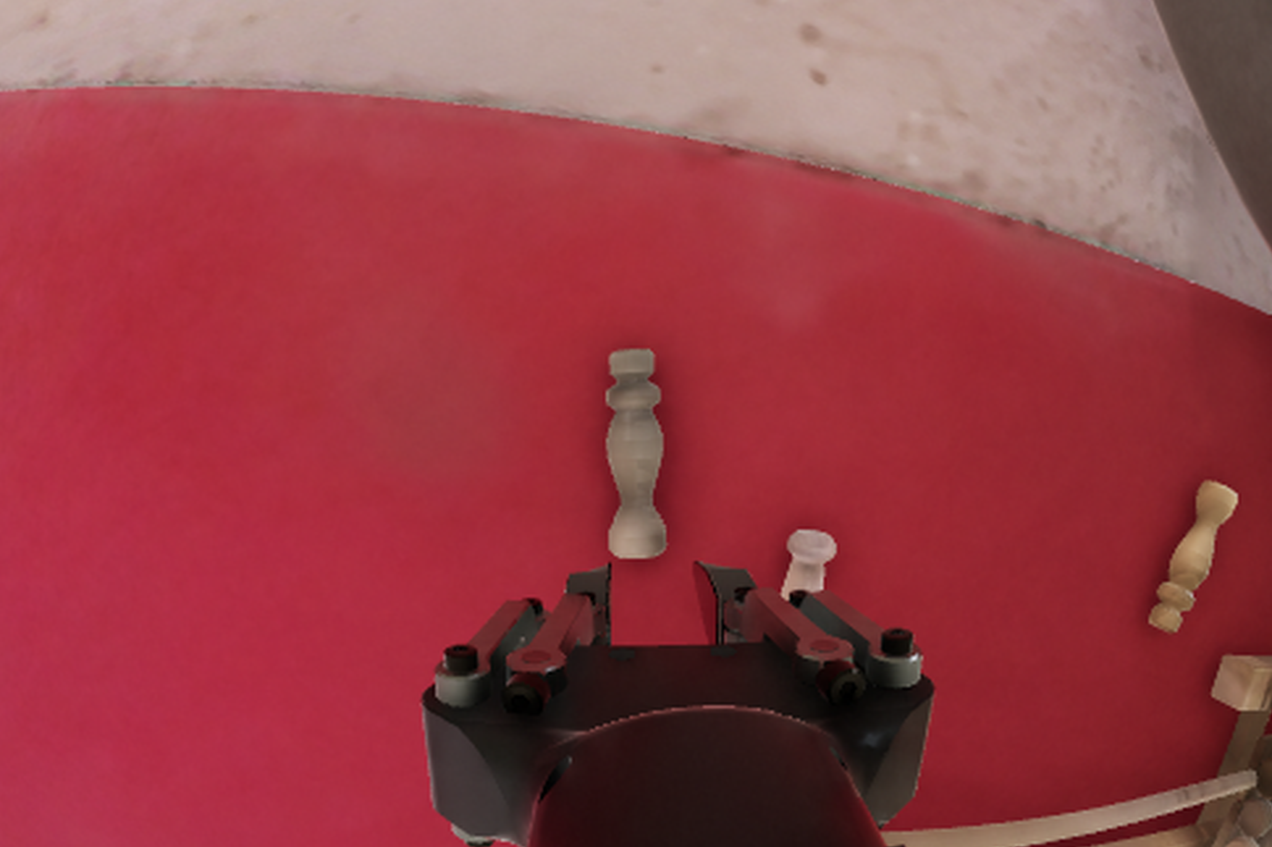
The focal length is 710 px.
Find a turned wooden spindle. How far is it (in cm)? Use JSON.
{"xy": [633, 454], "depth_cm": 24.6}
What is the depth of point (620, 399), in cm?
24.8
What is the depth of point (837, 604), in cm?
13.7
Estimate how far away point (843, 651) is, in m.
0.11
